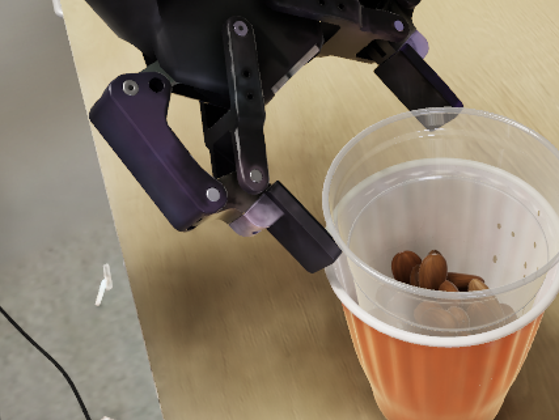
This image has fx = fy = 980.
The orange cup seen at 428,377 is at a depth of 39.7 cm.
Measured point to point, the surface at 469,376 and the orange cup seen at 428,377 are 1.7 cm apart.
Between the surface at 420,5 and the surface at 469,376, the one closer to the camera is the surface at 469,376.
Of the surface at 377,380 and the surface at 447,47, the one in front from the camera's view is the surface at 377,380.
